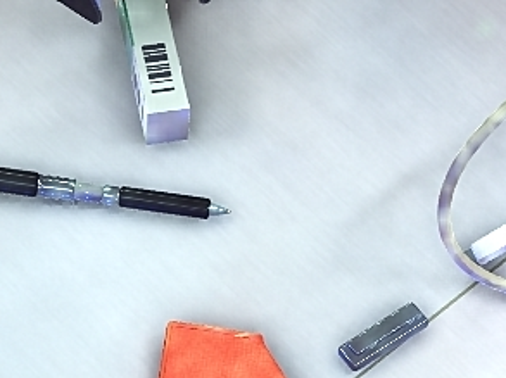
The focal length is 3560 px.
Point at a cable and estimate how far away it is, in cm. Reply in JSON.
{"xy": [505, 242], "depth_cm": 165.0}
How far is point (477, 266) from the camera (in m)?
1.637
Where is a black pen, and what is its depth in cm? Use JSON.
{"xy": [54, 187], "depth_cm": 164.4}
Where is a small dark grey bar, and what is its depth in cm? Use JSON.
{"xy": [396, 330], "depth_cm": 162.7}
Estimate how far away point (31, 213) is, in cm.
164.9
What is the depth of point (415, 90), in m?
1.700
